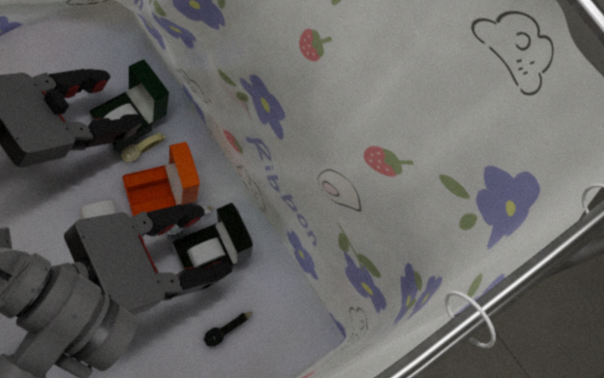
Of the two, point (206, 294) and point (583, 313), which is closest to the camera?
Point (206, 294)

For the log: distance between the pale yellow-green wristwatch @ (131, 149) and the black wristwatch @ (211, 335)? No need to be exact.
0.5 metres

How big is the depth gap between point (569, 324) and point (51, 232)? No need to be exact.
1.0 metres

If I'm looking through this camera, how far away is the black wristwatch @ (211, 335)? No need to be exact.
1.4 metres

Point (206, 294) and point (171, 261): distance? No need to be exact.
0.1 metres

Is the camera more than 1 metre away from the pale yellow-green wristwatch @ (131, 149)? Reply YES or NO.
YES

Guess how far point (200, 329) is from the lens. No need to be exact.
1.4 metres

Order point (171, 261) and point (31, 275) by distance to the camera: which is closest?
Point (31, 275)

